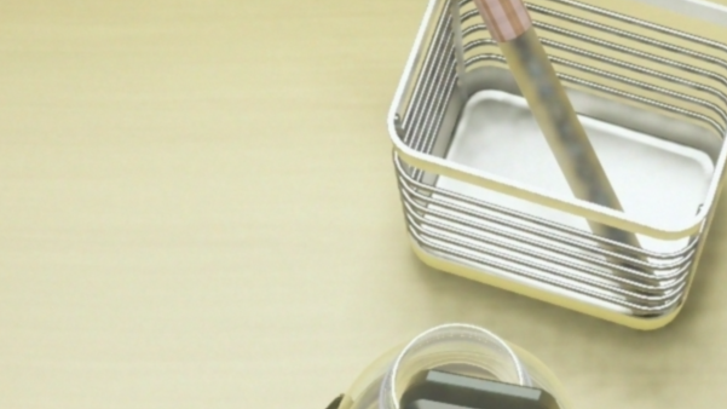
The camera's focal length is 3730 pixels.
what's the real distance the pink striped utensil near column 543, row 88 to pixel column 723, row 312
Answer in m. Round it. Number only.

0.1

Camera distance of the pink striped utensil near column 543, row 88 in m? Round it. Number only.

1.2

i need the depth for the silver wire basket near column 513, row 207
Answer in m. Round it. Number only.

1.3

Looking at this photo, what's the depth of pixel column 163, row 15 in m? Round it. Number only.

1.3

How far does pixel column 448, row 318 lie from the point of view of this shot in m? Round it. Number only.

1.3

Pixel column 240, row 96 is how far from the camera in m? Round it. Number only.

1.3

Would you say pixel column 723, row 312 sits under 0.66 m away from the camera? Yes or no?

No

